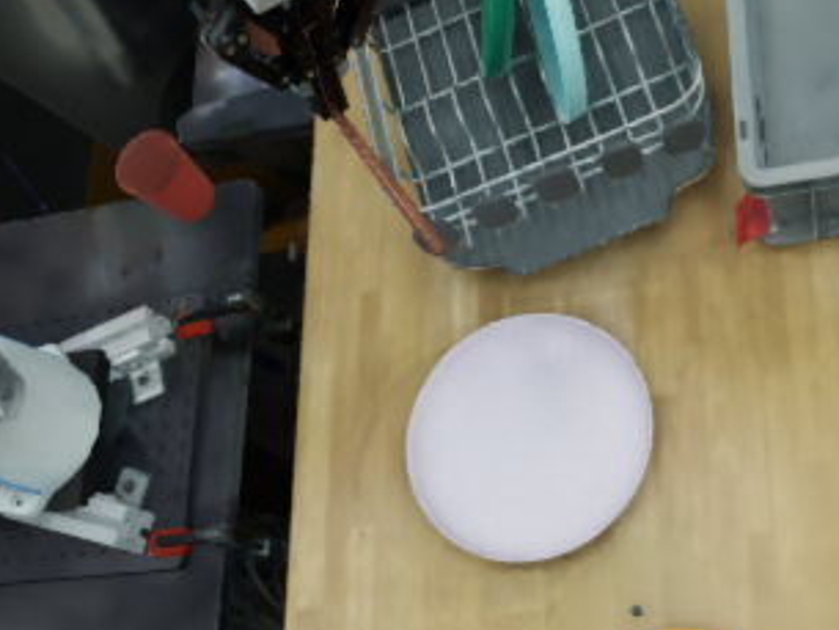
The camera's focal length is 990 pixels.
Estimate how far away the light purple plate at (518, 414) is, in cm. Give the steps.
Actual size ≈ 24.4 cm
Edge pixels: (529, 313), (529, 560)
Apparent size = 560 - 313 = 247 px
Distance = focal length · actual size / apparent size = 990 · 24.4 / 247 = 97.8 cm
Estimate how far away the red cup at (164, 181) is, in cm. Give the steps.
Actual size ≈ 6.7 cm
Edge pixels: (146, 200), (189, 157)
Apparent size = √((189 - 146)² + (200 - 157)²) = 61 px
Distance = focal length · actual size / apparent size = 990 · 6.7 / 61 = 108.7 cm
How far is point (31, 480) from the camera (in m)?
0.979
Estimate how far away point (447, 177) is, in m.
1.032
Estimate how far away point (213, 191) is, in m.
1.139
